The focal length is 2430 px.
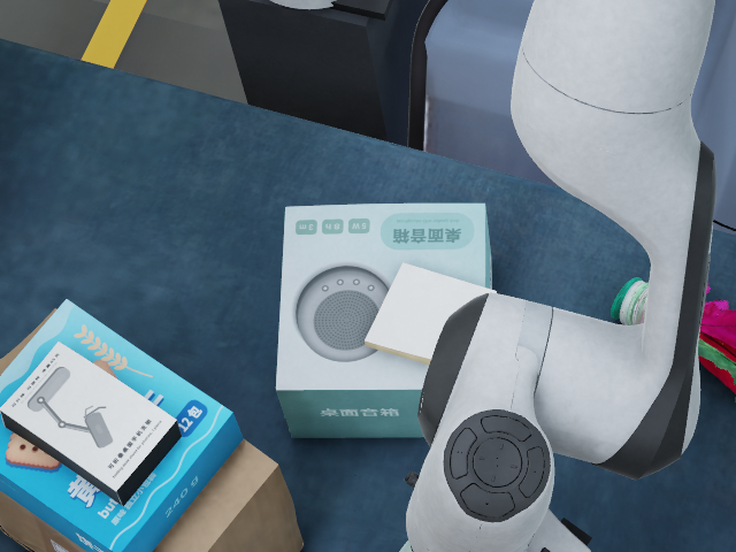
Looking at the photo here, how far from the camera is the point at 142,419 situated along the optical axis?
1.711 m

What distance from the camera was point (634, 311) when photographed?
75.85 inches

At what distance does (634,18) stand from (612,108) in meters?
0.061

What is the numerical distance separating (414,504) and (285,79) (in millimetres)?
685

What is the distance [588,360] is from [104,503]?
1.188ft

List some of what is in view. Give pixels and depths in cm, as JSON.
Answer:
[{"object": "white product box", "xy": [62, 424], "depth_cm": 171.3}]

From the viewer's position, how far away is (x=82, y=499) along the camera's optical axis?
1713 millimetres

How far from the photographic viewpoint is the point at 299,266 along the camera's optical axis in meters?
1.905

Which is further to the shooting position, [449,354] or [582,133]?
[449,354]

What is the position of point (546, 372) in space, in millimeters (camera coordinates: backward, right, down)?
(-1607, 119, 64)

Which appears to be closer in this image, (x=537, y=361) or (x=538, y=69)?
(x=538, y=69)

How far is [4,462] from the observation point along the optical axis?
173.0cm

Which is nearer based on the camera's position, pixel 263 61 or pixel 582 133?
pixel 582 133

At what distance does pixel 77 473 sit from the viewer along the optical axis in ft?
5.641

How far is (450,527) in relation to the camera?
1.582m

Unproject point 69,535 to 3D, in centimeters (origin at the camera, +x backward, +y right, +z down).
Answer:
(-174.0, -21.4, 18.6)

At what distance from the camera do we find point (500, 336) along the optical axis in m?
1.611

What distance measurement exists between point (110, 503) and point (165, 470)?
4.4 cm
